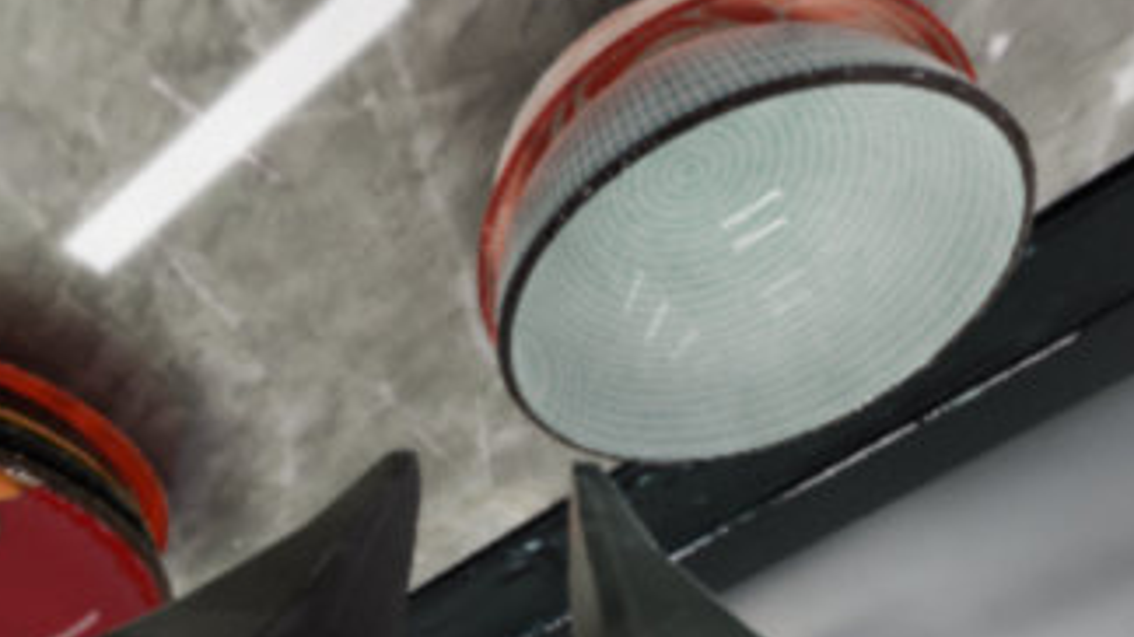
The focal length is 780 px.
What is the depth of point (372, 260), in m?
0.22
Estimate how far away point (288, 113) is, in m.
0.19
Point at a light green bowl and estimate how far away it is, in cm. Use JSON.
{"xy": [820, 183], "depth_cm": 19.2}
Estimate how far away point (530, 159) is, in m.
0.18
